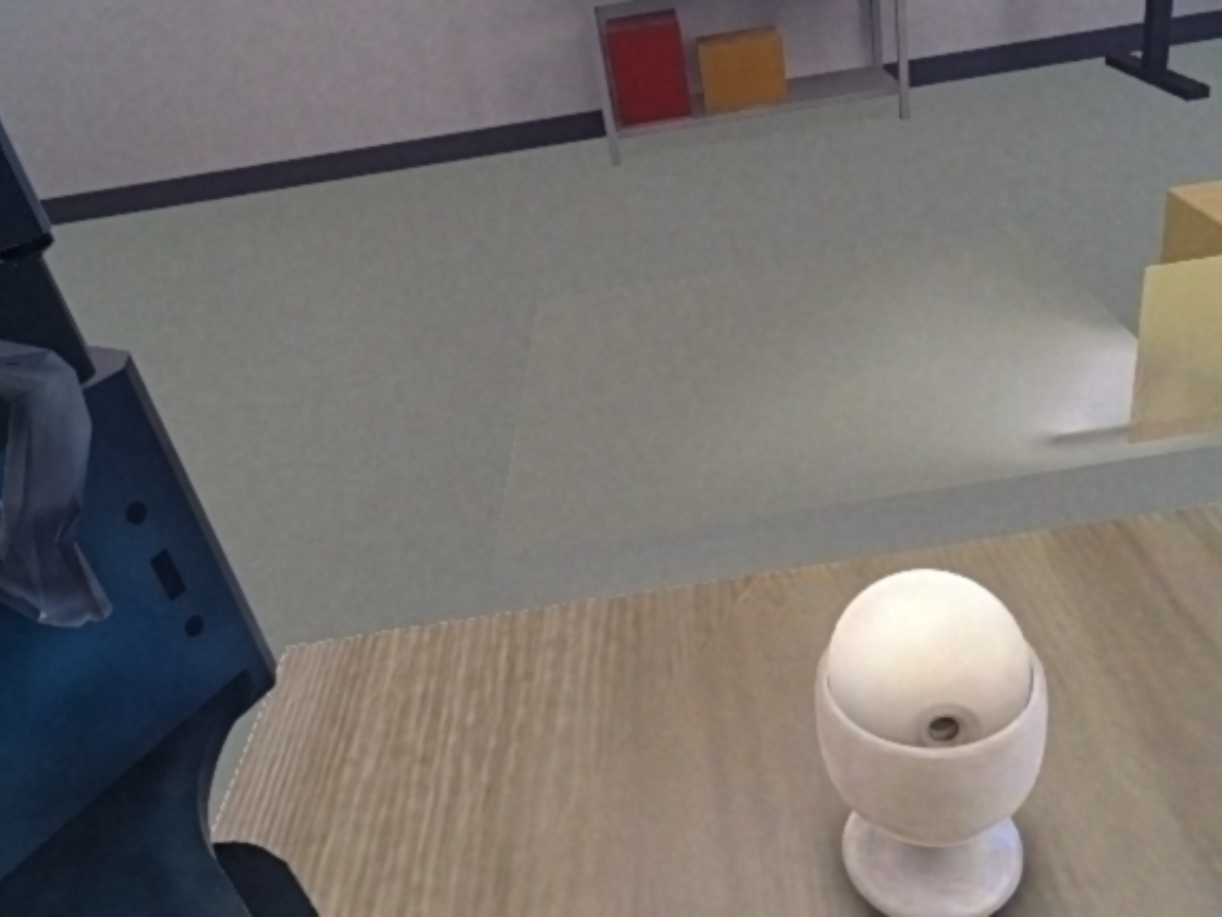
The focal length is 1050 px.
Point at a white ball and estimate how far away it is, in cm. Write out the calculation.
Location: (913, 627)
Opposite edges: (827, 659), (1028, 659)
Apparent span = 1028 - 827 = 201 px
True span ~ 4.0 cm
Depth = focal length * true span / apparent span = 1050 * 4.0 / 201 = 20.9 cm
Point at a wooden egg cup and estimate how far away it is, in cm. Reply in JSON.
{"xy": [909, 848], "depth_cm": 24.0}
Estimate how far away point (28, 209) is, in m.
0.071
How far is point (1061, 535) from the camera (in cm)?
35.2
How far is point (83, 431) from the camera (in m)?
0.065
